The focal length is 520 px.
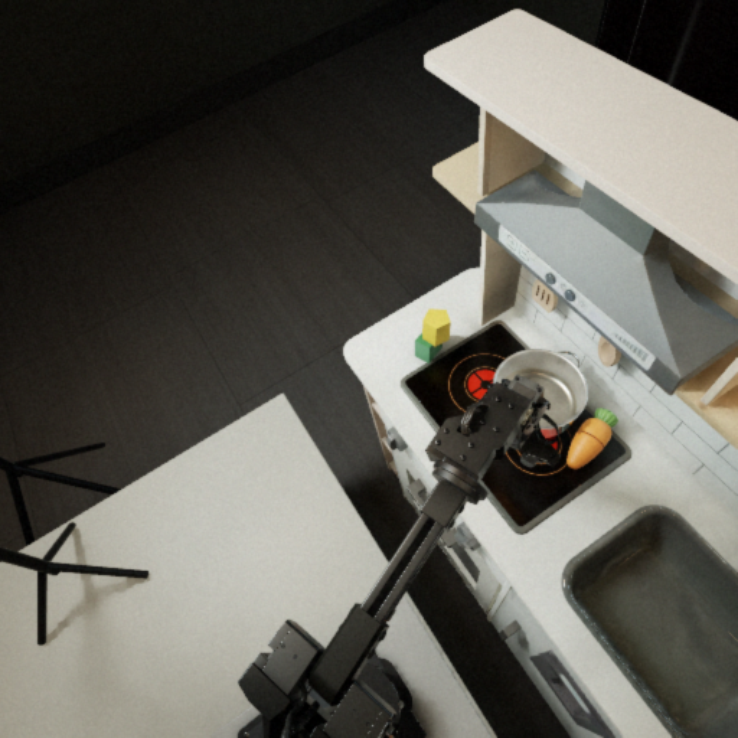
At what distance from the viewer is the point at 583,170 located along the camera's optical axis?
1.347ft

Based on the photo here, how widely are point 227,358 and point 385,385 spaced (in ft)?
2.905

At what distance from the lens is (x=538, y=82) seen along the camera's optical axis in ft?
1.540

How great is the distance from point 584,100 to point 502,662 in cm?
103.5

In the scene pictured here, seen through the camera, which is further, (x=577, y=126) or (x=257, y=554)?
(x=257, y=554)

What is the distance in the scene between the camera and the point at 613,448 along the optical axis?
0.690 m

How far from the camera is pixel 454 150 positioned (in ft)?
6.209

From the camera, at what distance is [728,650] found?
2.011ft

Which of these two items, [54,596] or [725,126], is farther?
[54,596]

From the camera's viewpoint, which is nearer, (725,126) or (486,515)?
(725,126)

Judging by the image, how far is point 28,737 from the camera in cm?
72.3

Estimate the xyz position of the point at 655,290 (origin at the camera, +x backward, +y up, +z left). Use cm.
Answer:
(-44.5, 6.7, -24.4)

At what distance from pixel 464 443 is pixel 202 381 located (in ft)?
4.069

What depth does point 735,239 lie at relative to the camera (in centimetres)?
35.1

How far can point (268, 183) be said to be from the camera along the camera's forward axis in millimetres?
1941

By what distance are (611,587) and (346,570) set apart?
1.189 ft

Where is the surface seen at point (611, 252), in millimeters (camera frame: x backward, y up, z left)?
(-467, 104, -218)
